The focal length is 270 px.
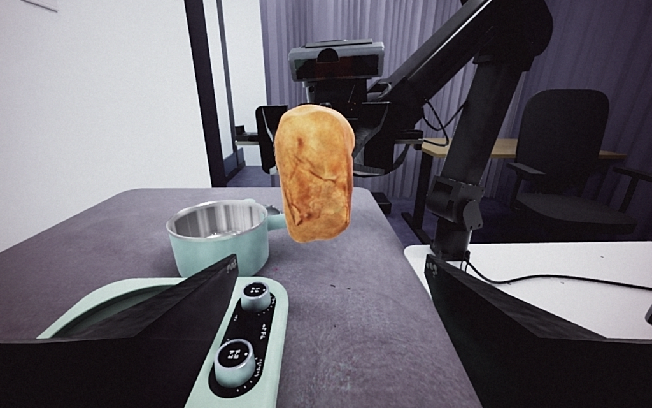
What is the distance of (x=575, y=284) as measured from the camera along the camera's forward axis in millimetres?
446

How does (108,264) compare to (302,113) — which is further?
(108,264)

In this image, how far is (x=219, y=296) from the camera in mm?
103

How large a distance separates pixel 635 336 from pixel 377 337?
333mm

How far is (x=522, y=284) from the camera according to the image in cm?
44.4

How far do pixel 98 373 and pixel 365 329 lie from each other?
0.343 meters

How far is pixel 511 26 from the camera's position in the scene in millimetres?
368

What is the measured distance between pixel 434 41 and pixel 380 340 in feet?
1.292

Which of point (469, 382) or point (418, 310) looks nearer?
point (469, 382)

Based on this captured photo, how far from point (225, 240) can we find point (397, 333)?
274 mm

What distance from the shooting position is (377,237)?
1.960ft

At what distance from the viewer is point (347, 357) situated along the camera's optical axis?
31.8cm

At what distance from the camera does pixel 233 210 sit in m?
0.541

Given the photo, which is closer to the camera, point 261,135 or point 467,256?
point 261,135

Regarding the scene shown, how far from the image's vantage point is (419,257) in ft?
1.687

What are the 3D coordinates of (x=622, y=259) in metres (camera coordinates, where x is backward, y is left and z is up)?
(-0.517, -0.570, -0.107)

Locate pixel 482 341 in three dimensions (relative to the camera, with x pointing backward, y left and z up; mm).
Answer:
(-84, -49, -43)
